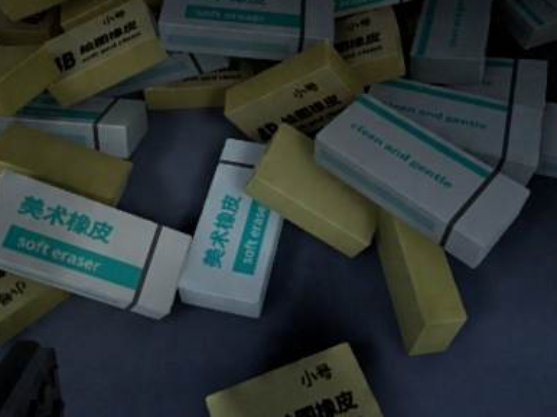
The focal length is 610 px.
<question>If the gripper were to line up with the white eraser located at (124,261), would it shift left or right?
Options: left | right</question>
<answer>left</answer>
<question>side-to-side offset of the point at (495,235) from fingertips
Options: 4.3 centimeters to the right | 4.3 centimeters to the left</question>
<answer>4.3 centimeters to the right</answer>
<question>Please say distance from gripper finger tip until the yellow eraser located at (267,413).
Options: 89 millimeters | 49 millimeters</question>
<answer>49 millimeters</answer>
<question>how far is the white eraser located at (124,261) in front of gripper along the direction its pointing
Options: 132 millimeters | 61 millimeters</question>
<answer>61 millimeters</answer>
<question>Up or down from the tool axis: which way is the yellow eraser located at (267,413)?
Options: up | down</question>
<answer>down</answer>
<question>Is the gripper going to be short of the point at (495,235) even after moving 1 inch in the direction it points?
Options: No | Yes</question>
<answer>Yes</answer>
